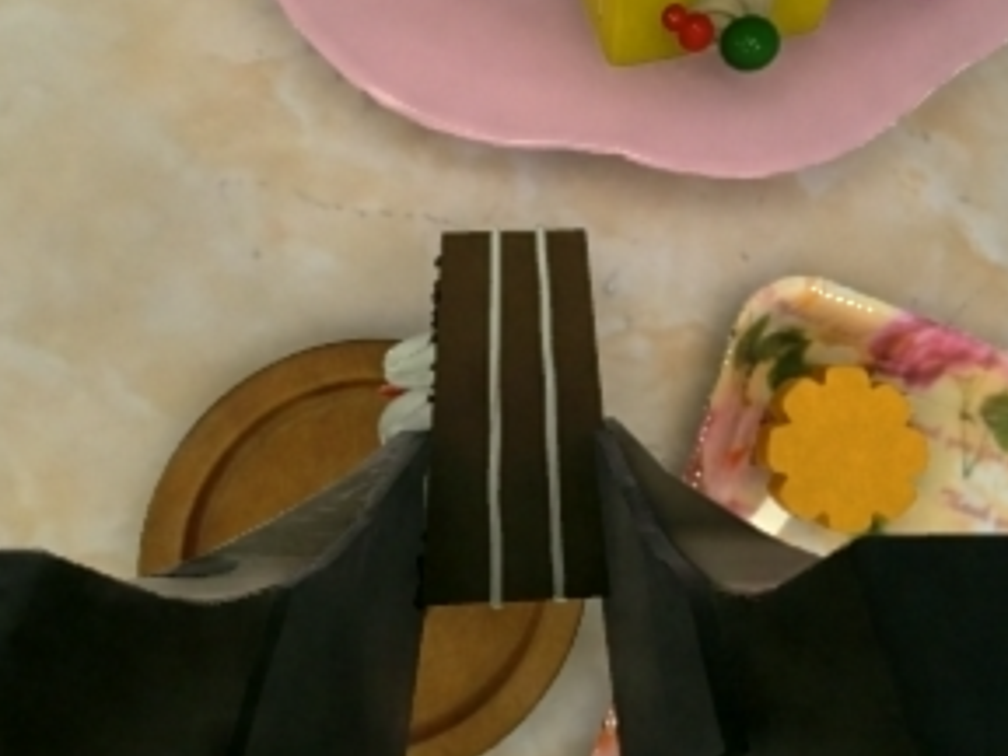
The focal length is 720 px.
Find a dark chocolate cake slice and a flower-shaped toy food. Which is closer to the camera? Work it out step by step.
Dark chocolate cake slice: pixel (530, 509), depth ≈ 12.3 cm
Flower-shaped toy food: pixel (859, 460), depth ≈ 19.2 cm
Compare the depths: 12.3 < 19.2
Answer: dark chocolate cake slice
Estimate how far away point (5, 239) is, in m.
0.189
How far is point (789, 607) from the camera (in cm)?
4.3
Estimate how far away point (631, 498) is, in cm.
9.4
